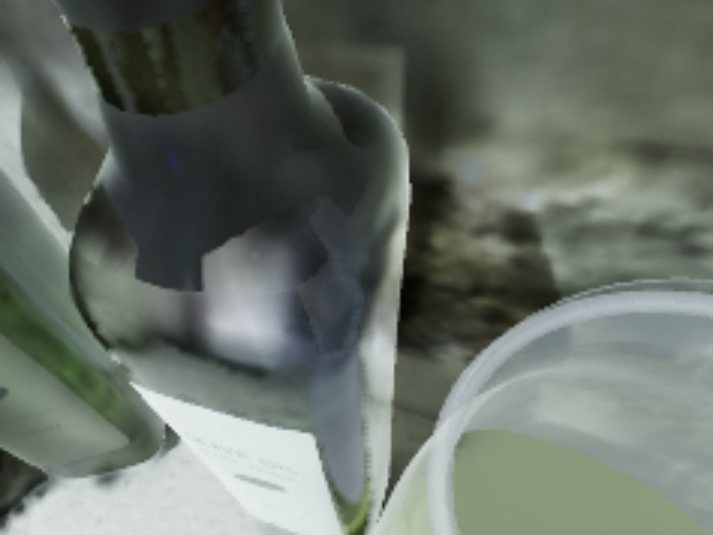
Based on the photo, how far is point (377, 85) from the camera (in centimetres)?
13.9

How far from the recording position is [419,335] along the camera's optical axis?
0.222 metres

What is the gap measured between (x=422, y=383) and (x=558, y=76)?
15.3 cm

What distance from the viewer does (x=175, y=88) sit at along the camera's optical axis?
0.062 meters

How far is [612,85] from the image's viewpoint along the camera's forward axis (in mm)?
126

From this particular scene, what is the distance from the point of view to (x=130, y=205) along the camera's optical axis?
0.252 feet

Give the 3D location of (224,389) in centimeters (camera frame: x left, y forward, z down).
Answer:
(2.3, 9.2, 2.1)

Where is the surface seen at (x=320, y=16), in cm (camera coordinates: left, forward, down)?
(1.0, 12.9, -5.2)

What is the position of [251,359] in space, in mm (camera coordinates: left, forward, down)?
(16, 81, 14)

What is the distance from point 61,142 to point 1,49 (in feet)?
0.122

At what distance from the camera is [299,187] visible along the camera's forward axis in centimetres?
7.8

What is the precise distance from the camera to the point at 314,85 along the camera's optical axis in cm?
9.1

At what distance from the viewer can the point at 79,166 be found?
0.662 ft

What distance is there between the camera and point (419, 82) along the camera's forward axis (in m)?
0.136
